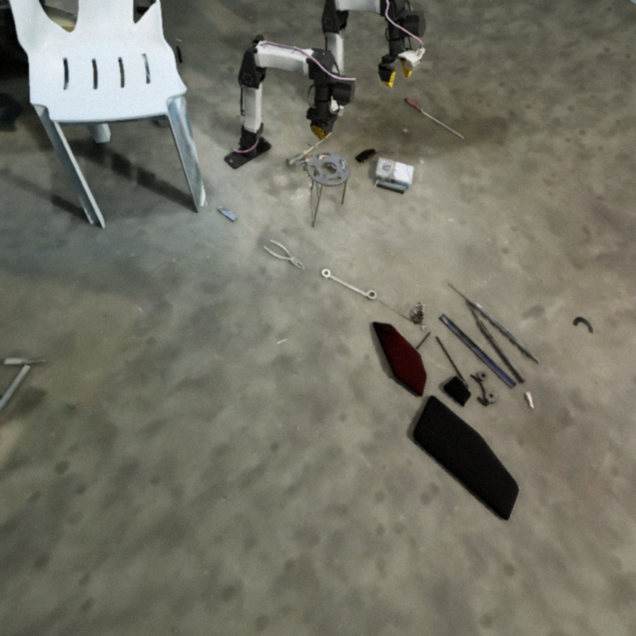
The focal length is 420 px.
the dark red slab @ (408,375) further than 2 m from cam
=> nope
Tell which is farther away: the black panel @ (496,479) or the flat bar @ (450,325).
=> flat bar
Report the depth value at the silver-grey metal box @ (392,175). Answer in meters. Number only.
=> 1.74
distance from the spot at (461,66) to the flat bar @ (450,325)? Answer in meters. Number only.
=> 1.46
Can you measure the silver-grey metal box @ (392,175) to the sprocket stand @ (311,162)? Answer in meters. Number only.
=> 0.41
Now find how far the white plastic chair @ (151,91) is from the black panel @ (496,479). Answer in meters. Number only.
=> 1.55
